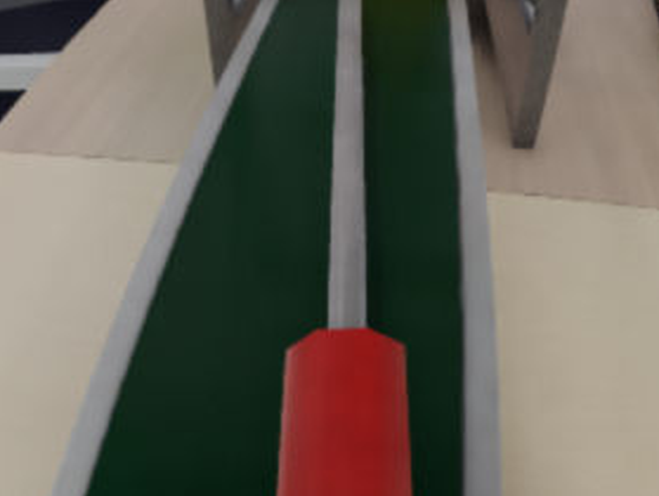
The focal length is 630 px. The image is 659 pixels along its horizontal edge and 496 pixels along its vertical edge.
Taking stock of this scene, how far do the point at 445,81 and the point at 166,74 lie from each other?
0.696 ft

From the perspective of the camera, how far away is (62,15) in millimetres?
1080

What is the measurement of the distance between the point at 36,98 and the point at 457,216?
30.2 cm

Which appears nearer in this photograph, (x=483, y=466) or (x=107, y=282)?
(x=483, y=466)

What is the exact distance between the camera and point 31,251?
0.893ft

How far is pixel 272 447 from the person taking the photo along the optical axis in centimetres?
13.0

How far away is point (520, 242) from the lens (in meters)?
0.27

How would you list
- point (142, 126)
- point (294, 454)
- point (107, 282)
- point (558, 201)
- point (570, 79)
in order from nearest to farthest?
point (294, 454) < point (107, 282) < point (558, 201) < point (142, 126) < point (570, 79)

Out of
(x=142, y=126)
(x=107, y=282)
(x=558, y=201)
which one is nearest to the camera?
(x=107, y=282)

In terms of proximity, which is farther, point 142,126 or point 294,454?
point 142,126

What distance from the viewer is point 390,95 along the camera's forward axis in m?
0.22

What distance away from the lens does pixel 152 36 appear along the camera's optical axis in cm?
40.9

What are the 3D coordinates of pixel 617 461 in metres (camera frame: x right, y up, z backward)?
(0.102, -0.077, -0.199)

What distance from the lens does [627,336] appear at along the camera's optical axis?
235 millimetres

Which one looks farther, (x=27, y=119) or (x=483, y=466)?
(x=27, y=119)

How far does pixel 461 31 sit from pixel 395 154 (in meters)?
0.09

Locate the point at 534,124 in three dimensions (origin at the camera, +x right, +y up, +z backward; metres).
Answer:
(0.105, 0.063, -0.304)

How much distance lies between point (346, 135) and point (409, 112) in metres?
0.09

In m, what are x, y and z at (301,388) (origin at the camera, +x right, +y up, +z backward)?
(-0.004, -0.020, -0.087)

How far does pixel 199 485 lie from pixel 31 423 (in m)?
0.12

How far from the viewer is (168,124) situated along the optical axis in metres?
0.34

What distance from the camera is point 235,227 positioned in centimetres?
17.5

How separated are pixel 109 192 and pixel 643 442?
26.3cm
